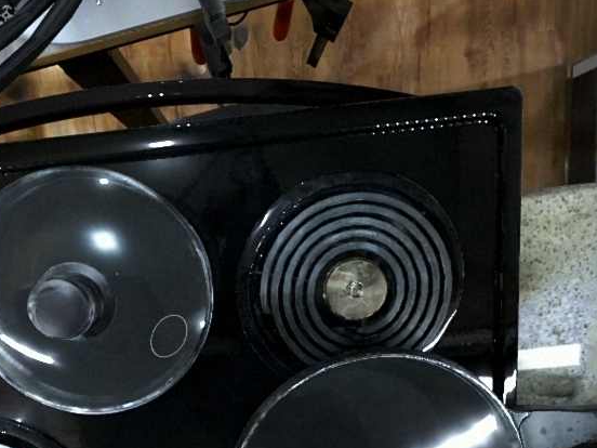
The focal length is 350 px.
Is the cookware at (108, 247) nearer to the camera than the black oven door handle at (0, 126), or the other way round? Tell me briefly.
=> Looks like the cookware.
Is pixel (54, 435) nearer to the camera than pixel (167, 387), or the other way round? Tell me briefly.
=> Looks like pixel (167, 387).
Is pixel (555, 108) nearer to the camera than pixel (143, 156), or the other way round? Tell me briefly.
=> Looks like pixel (143, 156).
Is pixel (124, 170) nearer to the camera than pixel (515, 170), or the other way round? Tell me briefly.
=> Looks like pixel (124, 170).
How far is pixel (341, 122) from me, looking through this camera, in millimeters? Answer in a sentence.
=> That's 361 millimetres.
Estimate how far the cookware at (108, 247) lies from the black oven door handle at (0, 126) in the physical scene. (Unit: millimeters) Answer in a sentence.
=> I get 269 millimetres.
